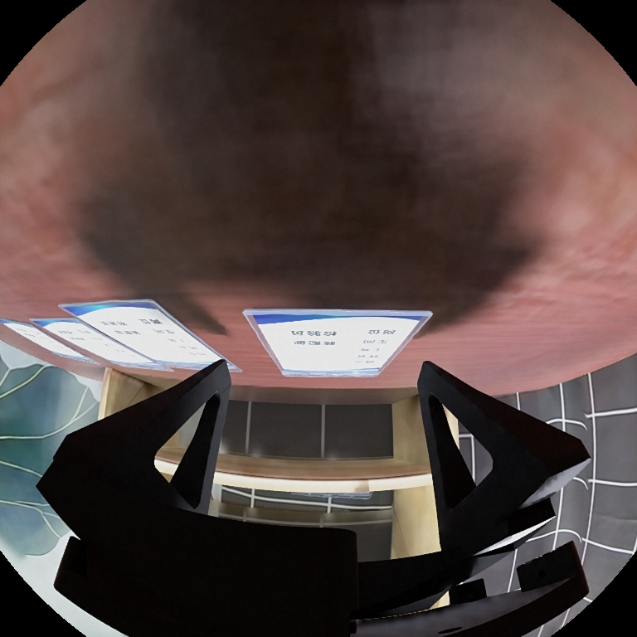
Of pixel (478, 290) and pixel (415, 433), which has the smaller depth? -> pixel (478, 290)
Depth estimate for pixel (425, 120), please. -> approximately 33 mm
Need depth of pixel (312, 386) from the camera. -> approximately 256 mm
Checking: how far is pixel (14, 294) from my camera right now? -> approximately 83 mm
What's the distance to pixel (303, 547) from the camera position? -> approximately 31 mm
